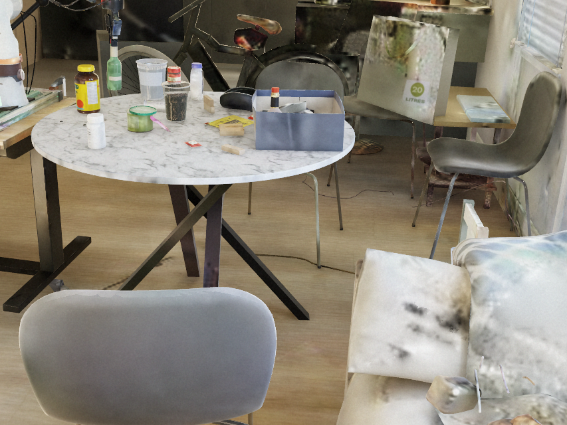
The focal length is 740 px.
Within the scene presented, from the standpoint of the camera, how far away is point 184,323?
51.08 inches

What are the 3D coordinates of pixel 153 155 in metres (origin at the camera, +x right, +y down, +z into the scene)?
(-0.377, -0.167, 2.144)

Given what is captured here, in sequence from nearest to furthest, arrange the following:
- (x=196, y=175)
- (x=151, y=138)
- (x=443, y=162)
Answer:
1. (x=196, y=175)
2. (x=151, y=138)
3. (x=443, y=162)

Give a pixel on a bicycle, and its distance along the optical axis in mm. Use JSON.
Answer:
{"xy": [250, 42], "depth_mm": 4396}

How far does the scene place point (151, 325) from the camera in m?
1.287

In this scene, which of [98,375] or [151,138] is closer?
[98,375]

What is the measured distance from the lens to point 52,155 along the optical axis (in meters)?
2.106

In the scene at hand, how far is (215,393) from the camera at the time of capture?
140.8cm

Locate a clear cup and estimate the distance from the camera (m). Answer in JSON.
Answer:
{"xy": [179, 95], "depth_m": 2.445}

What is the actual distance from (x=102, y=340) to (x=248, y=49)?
3.378m

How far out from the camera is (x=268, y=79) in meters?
3.415

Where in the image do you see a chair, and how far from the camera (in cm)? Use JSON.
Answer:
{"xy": [116, 382], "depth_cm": 135.2}

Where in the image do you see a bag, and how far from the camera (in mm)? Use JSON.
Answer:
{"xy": [423, 62], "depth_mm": 3692}

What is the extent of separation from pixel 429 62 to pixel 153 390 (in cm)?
272.2

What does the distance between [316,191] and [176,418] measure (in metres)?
1.749

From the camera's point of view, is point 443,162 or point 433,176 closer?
point 443,162

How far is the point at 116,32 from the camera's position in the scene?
2512 mm

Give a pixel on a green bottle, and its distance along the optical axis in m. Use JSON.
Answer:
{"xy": [113, 70], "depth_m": 2.581}

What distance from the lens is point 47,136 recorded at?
2.281m

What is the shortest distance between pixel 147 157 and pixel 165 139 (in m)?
0.182

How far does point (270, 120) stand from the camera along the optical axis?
219.0 centimetres

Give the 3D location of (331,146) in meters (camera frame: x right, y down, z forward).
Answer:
(0.145, -0.200, 2.229)
